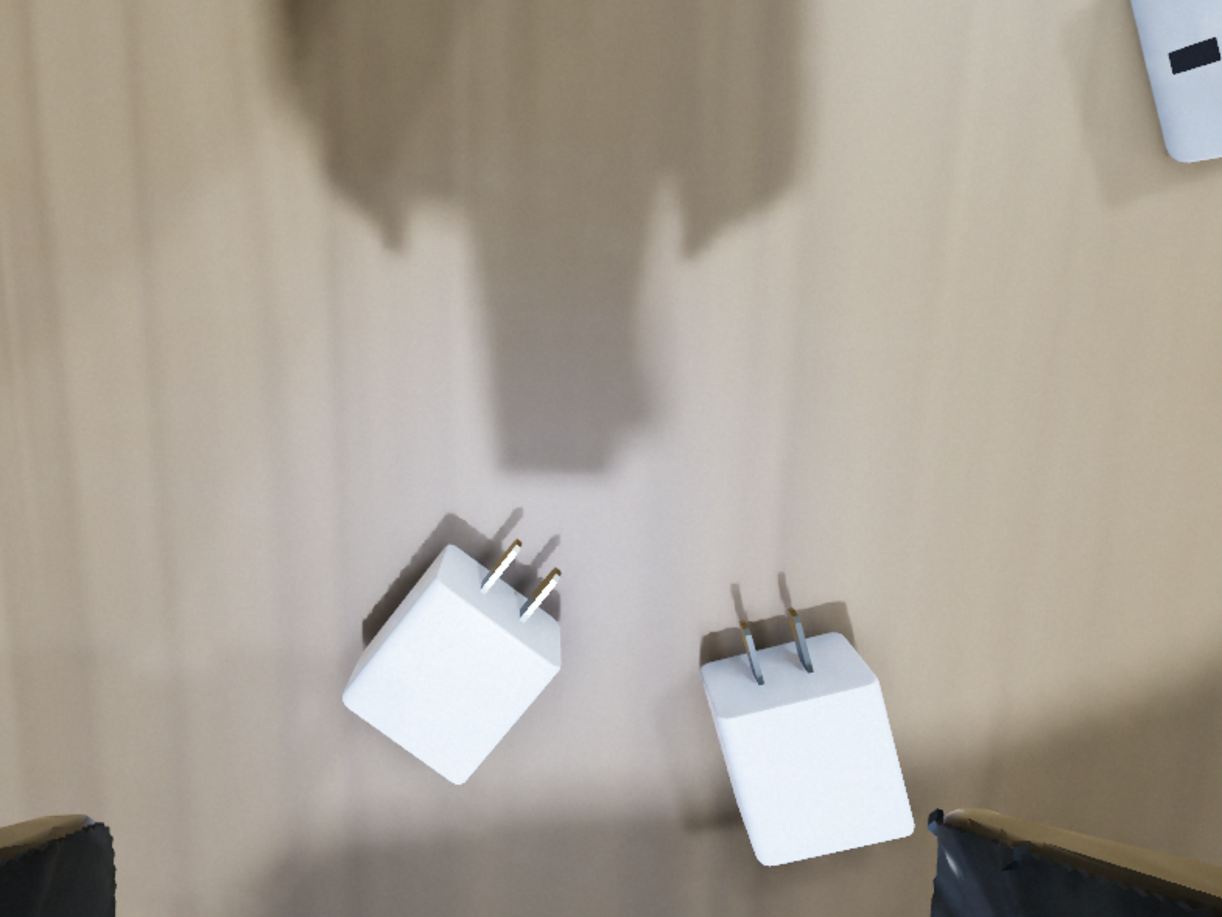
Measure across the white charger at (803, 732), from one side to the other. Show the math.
Actual size ~ 4.0 cm
Opposite edges: (723, 753), (885, 712)
Apparent size = sqrt((885 - 723)**2 + (753 - 712)**2) = 167 px
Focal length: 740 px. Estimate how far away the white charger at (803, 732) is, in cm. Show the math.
Depth = focal length * actual size / apparent size = 740 * 4.0 / 167 = 17.7 cm
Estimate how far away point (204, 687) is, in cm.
21.5
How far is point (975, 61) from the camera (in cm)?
17.9
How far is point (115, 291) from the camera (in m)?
0.20
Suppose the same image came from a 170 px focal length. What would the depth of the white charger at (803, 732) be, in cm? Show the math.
Depth = focal length * actual size / apparent size = 170 * 4.0 / 167 = 4.1 cm
